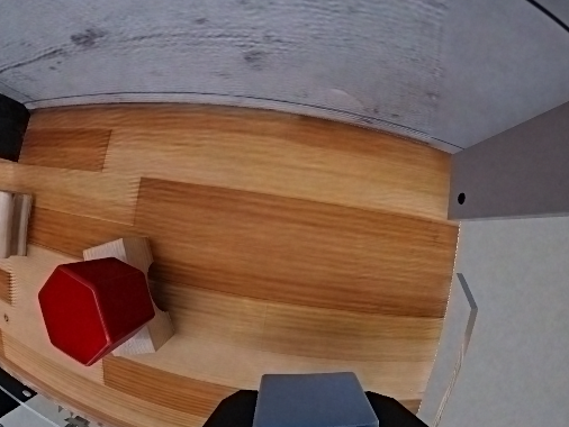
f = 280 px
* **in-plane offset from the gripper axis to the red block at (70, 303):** 8.9 centimetres to the left and 3.0 centimetres up
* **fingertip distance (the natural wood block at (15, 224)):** 22.9 centimetres
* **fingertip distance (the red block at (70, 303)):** 9.5 centimetres
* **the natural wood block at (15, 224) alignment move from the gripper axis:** 20.9 centimetres to the left and 6.0 centimetres up
